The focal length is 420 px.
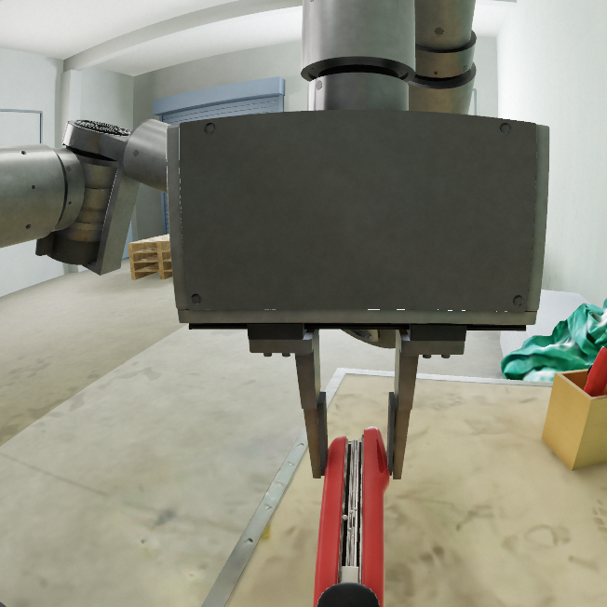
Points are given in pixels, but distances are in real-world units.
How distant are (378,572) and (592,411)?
0.384m

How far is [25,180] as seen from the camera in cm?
32.7

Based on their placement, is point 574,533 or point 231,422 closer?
point 574,533

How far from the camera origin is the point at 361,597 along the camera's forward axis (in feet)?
0.386

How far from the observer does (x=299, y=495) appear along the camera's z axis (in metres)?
0.425

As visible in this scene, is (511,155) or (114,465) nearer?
(511,155)

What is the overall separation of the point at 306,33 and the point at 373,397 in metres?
0.564

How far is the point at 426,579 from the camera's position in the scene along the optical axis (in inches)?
11.66

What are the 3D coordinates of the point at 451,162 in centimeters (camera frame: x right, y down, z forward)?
(5.4, -5.4, 14.5)

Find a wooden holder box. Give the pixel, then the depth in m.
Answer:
(590, 426), 0.388 m

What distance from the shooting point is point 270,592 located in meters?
0.298

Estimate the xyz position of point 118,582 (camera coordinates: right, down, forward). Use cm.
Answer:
(-60.8, 82.9, 102.6)

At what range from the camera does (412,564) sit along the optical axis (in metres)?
0.315

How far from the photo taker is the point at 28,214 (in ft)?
1.120

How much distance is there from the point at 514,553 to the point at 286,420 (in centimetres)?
172.5

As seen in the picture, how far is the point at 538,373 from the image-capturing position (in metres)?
1.095

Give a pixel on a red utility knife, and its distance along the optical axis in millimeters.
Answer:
(598, 382), 389 millimeters

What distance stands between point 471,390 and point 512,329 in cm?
52.2

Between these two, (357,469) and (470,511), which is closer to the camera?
(357,469)
